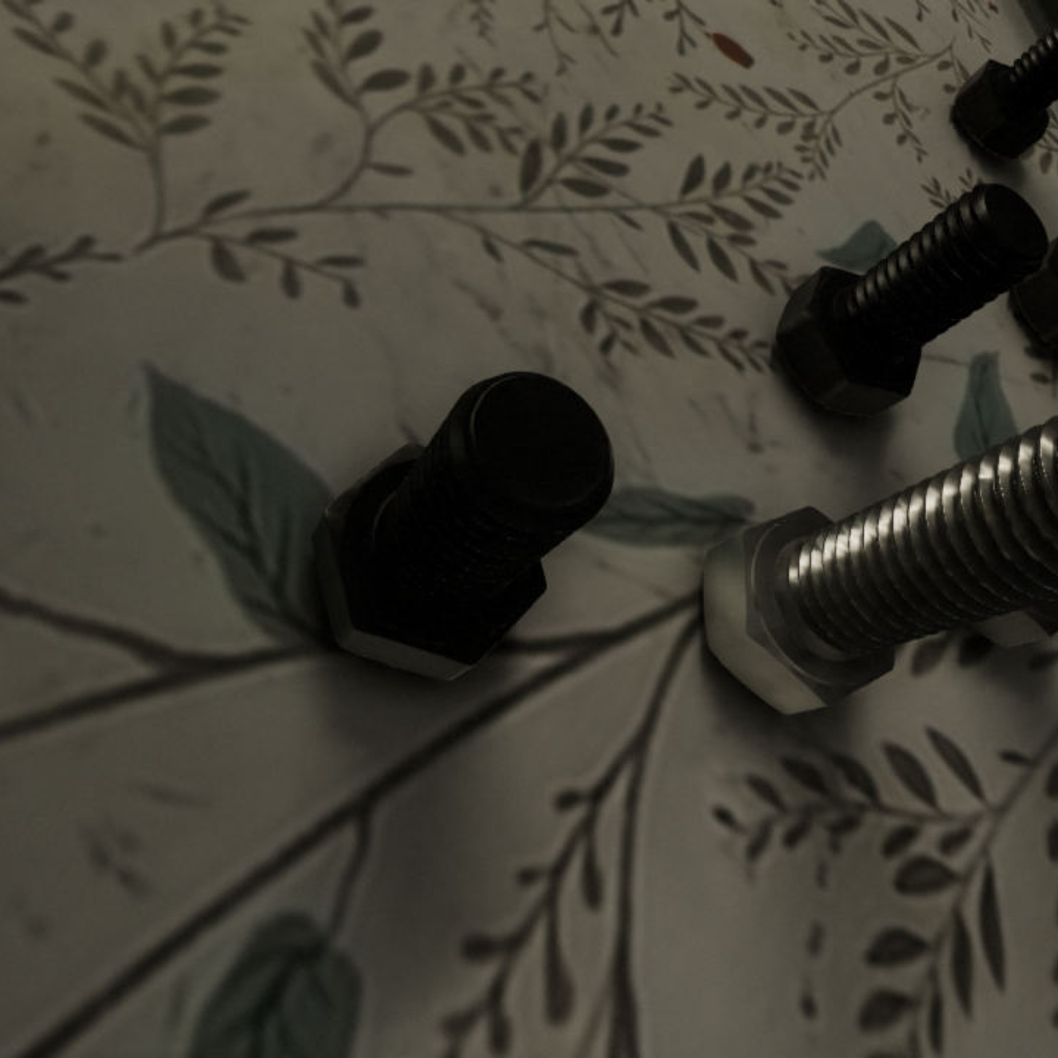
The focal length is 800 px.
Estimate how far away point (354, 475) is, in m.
0.09
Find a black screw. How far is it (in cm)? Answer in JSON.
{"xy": [418, 594], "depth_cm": 7.8}
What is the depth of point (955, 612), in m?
0.08
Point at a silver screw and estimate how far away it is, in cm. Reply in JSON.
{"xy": [980, 516], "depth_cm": 7.5}
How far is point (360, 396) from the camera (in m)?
0.10
